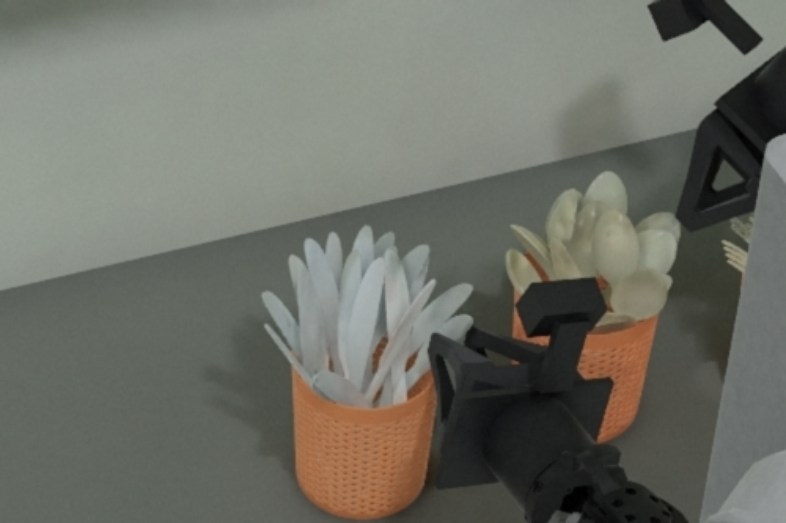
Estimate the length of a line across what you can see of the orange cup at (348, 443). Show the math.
True size ≈ 8.4 cm
Edge pixels: (295, 442), (430, 445)
Size in pixels = √((430 − 295)² + (445 − 442)²) = 135 px
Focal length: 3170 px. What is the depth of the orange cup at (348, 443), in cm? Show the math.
Distance = focal length × true size / size in pixels = 3170 × 8.4 / 135 = 197.2 cm
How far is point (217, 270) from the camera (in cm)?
214.3
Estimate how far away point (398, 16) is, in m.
2.067
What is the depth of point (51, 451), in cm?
203.3
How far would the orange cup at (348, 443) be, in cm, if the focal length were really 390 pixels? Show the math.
Distance = focal length × true size / size in pixels = 390 × 8.4 / 135 = 24.3 cm
